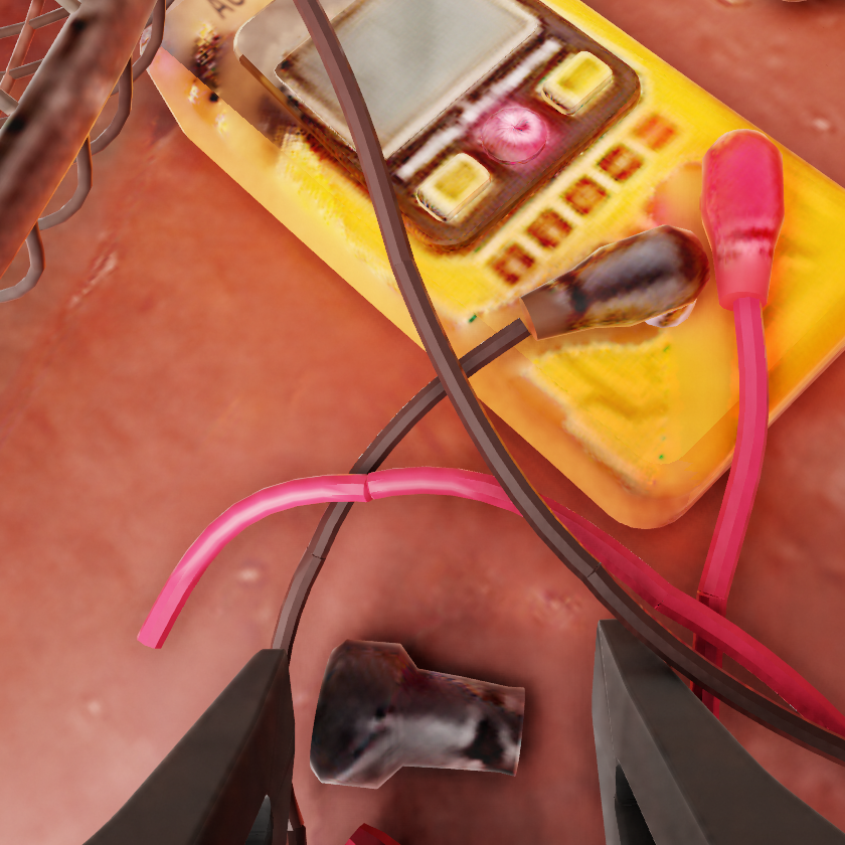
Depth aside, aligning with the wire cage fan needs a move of 3 centimetres to the left and 6 centimetres up.
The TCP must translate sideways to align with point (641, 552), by 3 centimetres to the right.
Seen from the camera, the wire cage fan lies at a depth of 9 centimetres.
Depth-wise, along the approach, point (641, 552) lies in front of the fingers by 2 centimetres.
